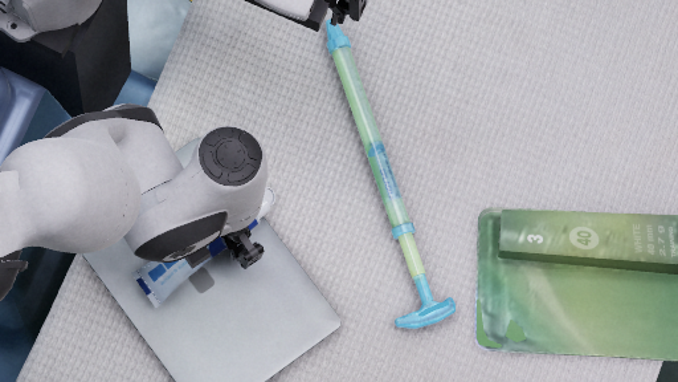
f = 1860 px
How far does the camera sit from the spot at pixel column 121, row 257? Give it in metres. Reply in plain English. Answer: It's 2.32 m away.
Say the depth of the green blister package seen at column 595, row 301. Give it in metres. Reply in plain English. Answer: It's roughly 2.37 m from the lens.
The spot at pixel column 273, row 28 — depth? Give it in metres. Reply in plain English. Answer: About 2.43 m from the camera.
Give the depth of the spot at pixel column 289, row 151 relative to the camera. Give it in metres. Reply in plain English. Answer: That's 2.39 m.
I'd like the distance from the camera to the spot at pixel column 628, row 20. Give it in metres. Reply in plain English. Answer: It's roughly 2.48 m from the lens.
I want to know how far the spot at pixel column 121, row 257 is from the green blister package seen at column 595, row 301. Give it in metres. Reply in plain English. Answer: Estimated: 0.60 m.
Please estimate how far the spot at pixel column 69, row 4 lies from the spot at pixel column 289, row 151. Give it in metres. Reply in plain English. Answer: Roughly 0.34 m.
